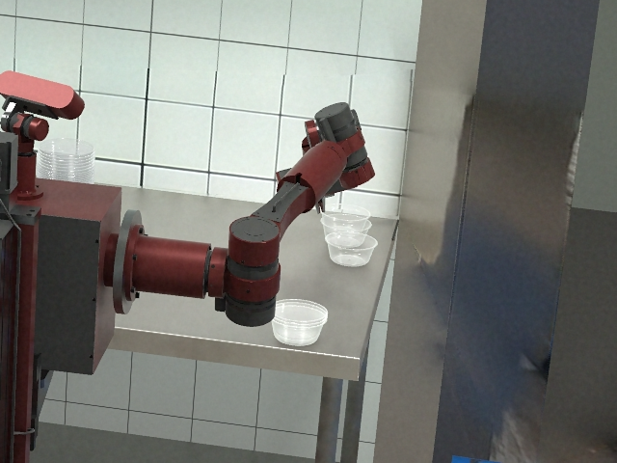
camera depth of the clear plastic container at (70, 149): 3.63 m
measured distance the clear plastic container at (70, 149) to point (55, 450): 0.92 m
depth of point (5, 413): 3.02 m
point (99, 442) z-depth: 4.33 m
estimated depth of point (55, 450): 4.27 m
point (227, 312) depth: 3.16 m
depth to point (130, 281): 3.11 m
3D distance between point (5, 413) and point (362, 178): 0.80 m
